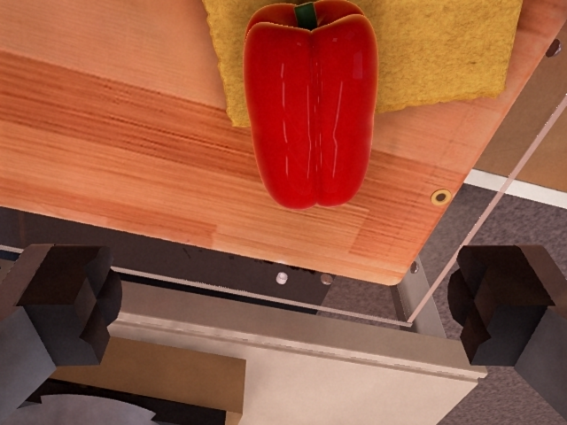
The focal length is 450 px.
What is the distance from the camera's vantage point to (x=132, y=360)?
1.072 ft

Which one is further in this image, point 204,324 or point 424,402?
point 424,402

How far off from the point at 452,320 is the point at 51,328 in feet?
3.490

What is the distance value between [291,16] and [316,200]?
63mm

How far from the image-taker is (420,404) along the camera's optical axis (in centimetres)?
40.2

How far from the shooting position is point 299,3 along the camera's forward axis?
0.157 m

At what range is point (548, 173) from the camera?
0.297 metres

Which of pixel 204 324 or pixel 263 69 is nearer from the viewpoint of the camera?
pixel 263 69

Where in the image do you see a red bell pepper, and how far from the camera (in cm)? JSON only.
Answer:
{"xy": [336, 44], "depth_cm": 12.6}

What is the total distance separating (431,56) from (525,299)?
116mm

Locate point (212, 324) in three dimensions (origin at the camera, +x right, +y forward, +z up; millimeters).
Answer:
(-53, 334, -84)

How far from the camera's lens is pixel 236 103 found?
17.9 cm

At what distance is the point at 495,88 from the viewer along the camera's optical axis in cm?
17.1

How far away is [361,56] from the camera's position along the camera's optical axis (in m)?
0.130

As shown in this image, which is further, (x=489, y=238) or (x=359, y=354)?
(x=489, y=238)

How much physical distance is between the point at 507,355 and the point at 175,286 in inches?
30.95

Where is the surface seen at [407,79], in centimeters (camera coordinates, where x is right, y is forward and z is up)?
(4.7, 17.0, 5.1)

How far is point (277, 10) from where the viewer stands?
14.4cm
